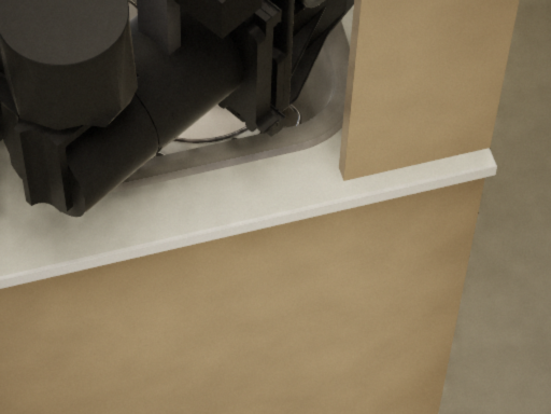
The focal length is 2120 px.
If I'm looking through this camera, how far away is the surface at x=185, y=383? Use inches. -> Roughly 47.9 inches
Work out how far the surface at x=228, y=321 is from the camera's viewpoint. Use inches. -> Roughly 46.1 inches
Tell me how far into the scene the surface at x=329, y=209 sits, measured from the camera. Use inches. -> Roughly 42.6 inches
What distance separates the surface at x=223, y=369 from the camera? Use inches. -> Roughly 47.8 inches
